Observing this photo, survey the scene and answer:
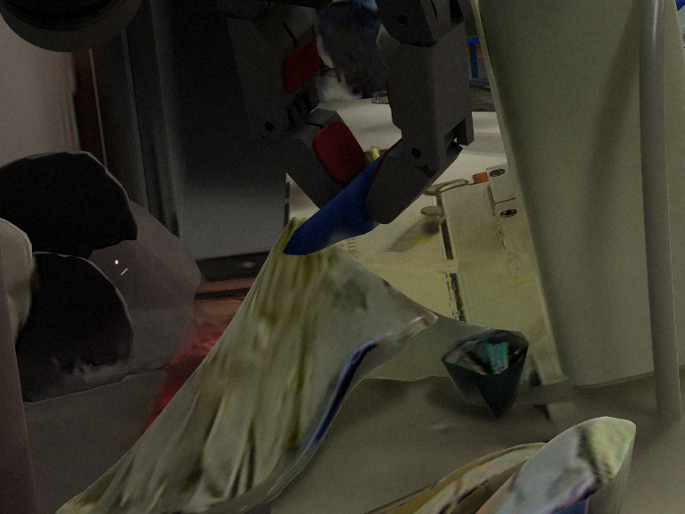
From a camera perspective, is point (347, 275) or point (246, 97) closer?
point (246, 97)

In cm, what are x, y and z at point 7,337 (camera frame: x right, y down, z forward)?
(-22.7, 5.5, 178.8)

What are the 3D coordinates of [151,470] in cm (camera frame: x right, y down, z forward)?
(-10.9, 12.2, 150.4)

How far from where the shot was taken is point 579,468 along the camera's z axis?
1.251 meters

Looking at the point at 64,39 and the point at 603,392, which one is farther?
the point at 603,392

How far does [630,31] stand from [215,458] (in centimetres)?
33.1

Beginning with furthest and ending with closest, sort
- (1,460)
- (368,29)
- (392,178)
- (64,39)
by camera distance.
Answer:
(368,29), (1,460), (392,178), (64,39)

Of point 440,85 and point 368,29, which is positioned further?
point 368,29

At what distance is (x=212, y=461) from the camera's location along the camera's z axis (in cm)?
147.2

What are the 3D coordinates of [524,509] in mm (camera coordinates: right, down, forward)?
(85, 118, 1236)

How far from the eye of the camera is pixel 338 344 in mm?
1492

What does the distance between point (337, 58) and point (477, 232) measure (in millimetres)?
493

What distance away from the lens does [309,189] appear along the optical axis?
4.689 ft

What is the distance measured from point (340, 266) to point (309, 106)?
14.9 cm

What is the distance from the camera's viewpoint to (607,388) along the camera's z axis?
60.28 inches

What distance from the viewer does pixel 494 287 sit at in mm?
1744

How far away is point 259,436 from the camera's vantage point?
1468 millimetres

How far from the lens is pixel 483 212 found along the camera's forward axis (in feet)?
6.357

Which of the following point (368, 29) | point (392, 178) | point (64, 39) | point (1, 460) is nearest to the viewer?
point (64, 39)

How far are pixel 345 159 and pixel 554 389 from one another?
0.675ft

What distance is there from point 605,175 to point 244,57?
0.226 m

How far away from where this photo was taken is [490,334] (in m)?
1.544

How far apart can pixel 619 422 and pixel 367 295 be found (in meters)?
0.264
